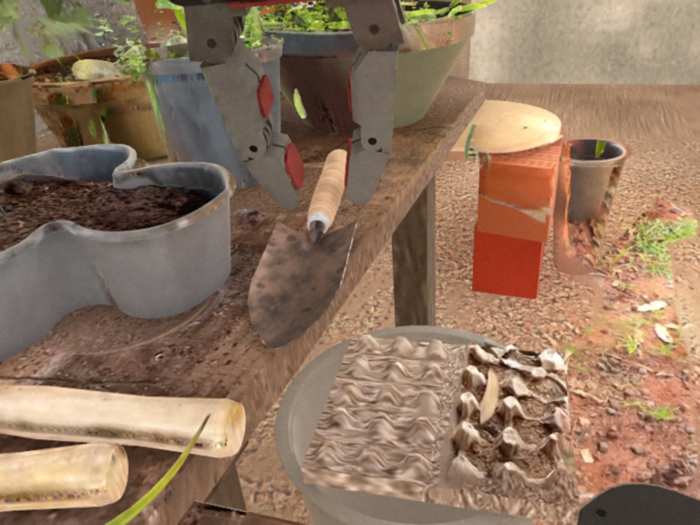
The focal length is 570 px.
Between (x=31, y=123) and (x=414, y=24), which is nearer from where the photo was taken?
(x=414, y=24)

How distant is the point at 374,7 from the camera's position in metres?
0.33

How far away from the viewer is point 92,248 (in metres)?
0.32

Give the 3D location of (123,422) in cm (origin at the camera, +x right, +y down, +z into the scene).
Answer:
(-9.5, 6.7, 24.0)

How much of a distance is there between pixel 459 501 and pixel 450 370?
6.97 inches

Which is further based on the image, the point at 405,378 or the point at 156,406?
the point at 405,378

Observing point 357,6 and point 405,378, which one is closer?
point 357,6

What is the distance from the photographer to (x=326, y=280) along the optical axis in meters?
0.35

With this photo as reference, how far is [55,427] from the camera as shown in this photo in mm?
245

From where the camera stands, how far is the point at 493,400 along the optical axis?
0.66 m

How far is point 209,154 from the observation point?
495 mm

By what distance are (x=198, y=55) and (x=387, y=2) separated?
122 mm

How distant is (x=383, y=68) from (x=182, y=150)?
223mm

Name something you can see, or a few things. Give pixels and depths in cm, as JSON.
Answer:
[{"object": "egg carton seed tray", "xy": [473, 458], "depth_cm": 58.8}, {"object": "metal trowel", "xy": [316, 264], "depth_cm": 37.6}]

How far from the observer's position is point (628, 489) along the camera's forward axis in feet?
2.60

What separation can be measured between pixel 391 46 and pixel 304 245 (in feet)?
0.47

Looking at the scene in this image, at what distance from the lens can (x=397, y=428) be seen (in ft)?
2.07

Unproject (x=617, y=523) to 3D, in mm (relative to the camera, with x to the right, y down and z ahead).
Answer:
(352, 343, 749)
